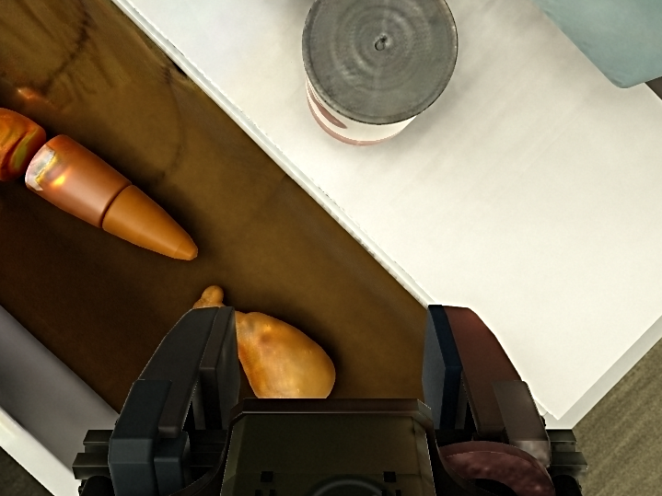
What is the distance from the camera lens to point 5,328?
0.305 metres

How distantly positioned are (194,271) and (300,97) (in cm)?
17.0

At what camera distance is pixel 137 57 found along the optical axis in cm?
32.8

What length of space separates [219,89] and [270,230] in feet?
0.420

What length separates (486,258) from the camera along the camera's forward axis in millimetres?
243

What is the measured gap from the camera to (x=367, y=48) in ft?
0.591

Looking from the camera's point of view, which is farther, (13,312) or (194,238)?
(194,238)

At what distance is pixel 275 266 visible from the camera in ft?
1.205

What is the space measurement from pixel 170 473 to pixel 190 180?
10.22 inches

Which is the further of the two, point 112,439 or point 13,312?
point 13,312

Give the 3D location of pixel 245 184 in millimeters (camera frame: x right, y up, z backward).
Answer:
(-46, 34, -355)

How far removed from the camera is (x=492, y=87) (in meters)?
0.240

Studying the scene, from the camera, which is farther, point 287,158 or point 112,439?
point 287,158

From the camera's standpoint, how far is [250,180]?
352 mm

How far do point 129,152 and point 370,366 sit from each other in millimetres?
181

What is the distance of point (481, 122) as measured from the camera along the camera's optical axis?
24.1 cm

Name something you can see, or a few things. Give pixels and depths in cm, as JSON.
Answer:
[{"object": "orange carrot", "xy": [53, 175], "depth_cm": 33.4}]

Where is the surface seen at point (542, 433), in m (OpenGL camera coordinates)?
(0.039, -0.034, -0.121)
